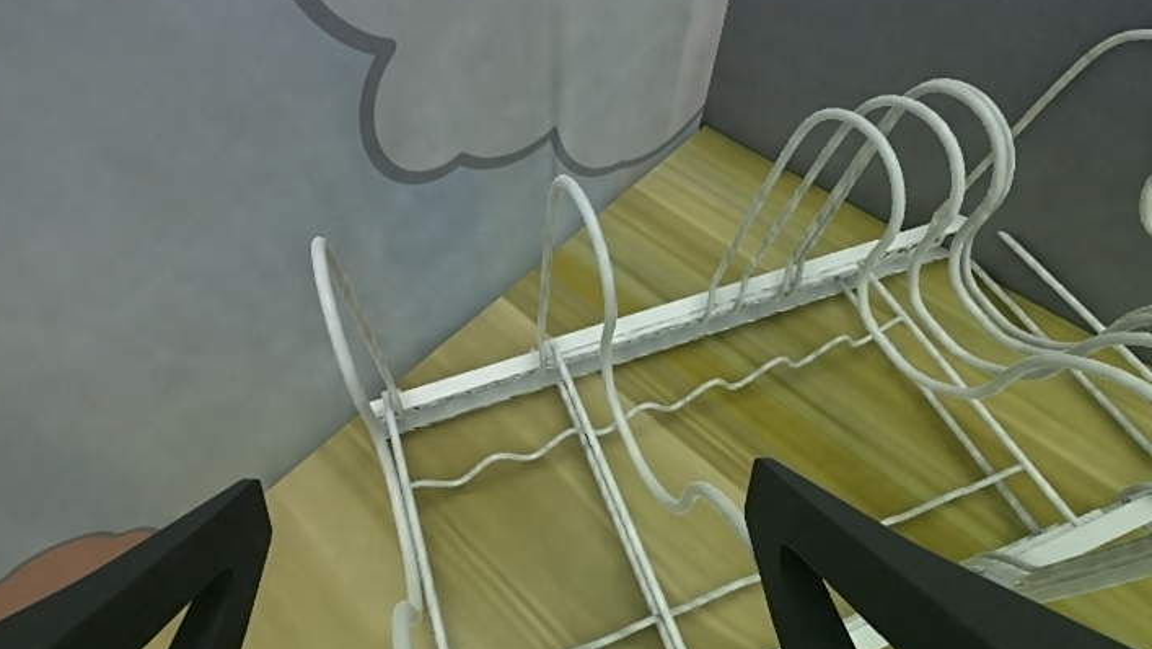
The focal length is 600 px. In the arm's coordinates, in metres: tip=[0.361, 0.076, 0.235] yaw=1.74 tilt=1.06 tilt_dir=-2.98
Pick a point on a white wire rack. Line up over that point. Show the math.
White wire rack: pixel (1059, 568)
Where the gripper would land: (509, 628)
Offset right in the picture ≈ 0.205 m
Offset up in the picture ≈ 0.009 m
Picture right, in the arm's axes = (cos(yaw), sin(yaw)) = (cos(1.74), sin(1.74)) = (-0.168, 0.986)
Picture up, in the arm's axes = (-sin(yaw), cos(yaw)) = (-0.986, -0.168)
Move = offset right · picture right + offset up · picture up = 0.205 · (-0.168, 0.986) + 0.009 · (-0.986, -0.168) = (-0.043, 0.201) m
Goal = tip + move = (0.361, 0.076) + (-0.043, 0.201) = (0.318, 0.277) m
Length of the move = √((-0.043)² + 0.201²) = 0.206 m
Lined up to begin with (within 0.02 m)? 0.206 ≥ 0.02, so no
